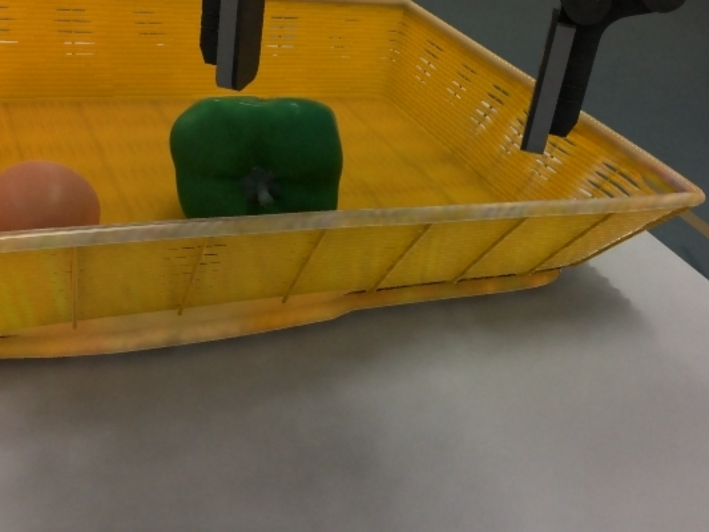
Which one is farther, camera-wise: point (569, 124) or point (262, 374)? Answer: Point (262, 374)
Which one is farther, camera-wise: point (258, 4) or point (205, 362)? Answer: Point (205, 362)
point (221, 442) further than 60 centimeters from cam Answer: No
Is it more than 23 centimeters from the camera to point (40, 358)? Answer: Yes
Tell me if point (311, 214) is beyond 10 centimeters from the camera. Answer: Yes
